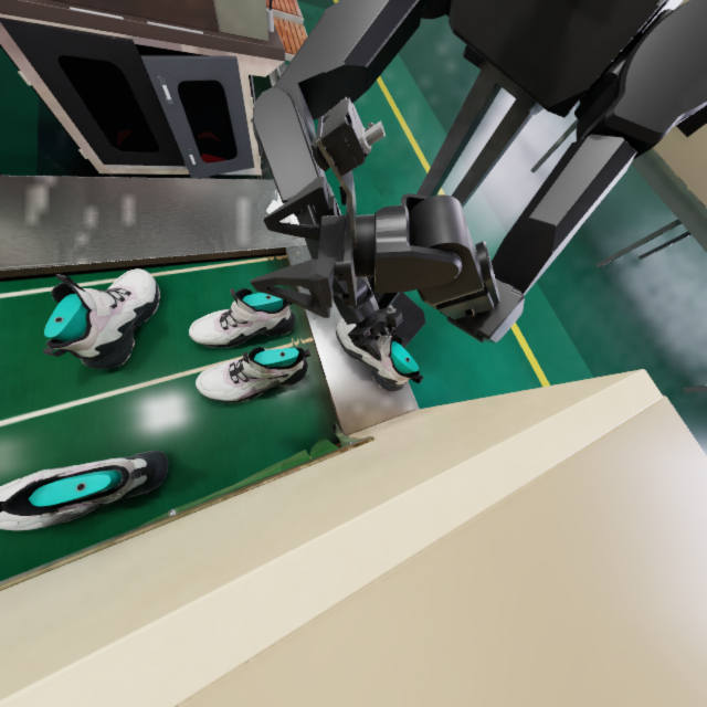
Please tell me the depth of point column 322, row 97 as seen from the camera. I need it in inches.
16.5

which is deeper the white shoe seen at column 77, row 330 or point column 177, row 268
point column 177, row 268

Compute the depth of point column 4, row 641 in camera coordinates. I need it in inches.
4.7

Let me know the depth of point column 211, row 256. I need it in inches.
26.3

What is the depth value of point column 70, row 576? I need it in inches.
7.6

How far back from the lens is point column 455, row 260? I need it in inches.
7.7

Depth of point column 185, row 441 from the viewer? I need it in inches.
20.5

